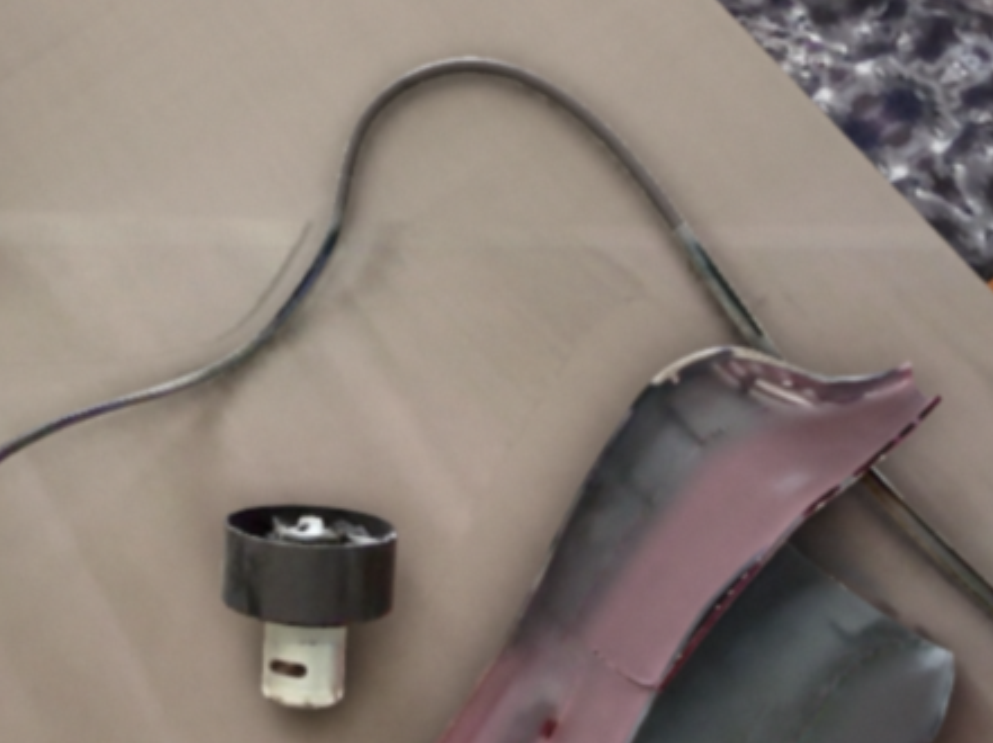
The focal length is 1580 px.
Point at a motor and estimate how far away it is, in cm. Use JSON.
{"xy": [273, 579], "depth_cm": 45.9}
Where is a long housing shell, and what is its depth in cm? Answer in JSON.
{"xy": [737, 422], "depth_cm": 49.5}
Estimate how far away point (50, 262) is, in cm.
57.9
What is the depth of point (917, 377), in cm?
49.6
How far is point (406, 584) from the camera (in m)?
0.505
